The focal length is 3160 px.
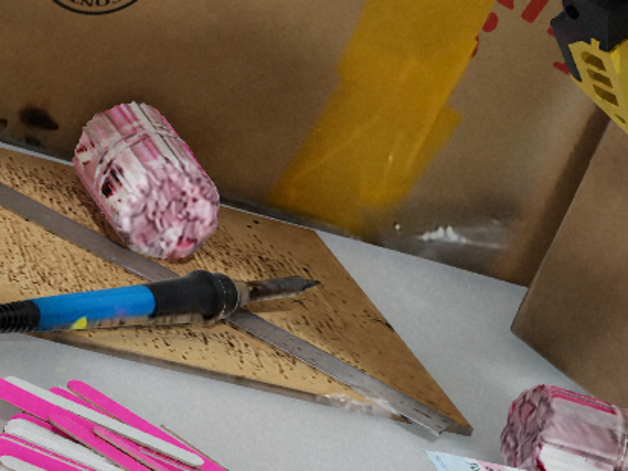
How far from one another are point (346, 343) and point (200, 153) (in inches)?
5.73

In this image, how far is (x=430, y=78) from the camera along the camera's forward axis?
1503 millimetres

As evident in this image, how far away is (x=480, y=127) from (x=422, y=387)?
18.4 centimetres

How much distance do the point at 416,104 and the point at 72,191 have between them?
179mm

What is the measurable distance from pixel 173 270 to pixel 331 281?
102 millimetres

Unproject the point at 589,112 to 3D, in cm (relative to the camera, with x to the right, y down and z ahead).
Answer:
(13.4, -6.0, 153.8)

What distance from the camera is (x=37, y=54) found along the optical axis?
1444 millimetres

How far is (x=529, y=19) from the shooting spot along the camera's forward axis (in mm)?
1499

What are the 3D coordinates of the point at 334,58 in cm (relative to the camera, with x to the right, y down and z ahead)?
(1.0, -8.3, 148.3)

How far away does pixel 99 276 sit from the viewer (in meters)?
1.352

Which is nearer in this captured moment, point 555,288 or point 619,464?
point 619,464

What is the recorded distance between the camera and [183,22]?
1452 millimetres

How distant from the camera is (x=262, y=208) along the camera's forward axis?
4.992 ft

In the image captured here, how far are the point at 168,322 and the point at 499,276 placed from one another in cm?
30.2

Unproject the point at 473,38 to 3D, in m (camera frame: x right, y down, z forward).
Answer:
(0.075, -0.093, 1.497)

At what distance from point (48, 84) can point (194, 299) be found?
173 millimetres

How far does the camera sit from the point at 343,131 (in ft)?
4.946

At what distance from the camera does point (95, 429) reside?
1176mm

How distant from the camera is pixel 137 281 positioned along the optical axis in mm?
1366
